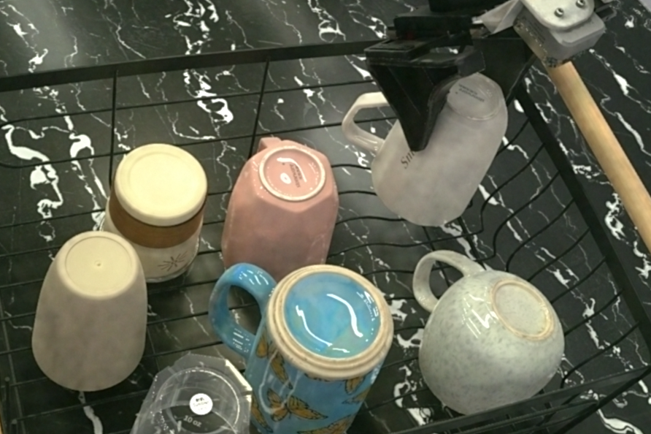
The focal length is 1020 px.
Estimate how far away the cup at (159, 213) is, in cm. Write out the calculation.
Real size ~ 7.1 cm
Opposite edges: (108, 199), (201, 225)
Size in the image = sqrt((201 - 108)**2 + (225 - 199)**2) = 97 px
Distance = focal length * real size / size in the image = 1020 * 7.1 / 97 = 74.7 cm
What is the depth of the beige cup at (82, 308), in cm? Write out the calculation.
Real size ~ 7.2 cm
Opposite edges: (38, 302), (146, 319)
Size in the image = sqrt((146 - 38)**2 + (319 - 302)**2) = 109 px
Distance = focal length * real size / size in the image = 1020 * 7.2 / 109 = 67.4 cm
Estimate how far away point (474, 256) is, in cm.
86.7
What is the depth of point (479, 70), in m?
0.66
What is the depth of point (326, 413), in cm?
67.9
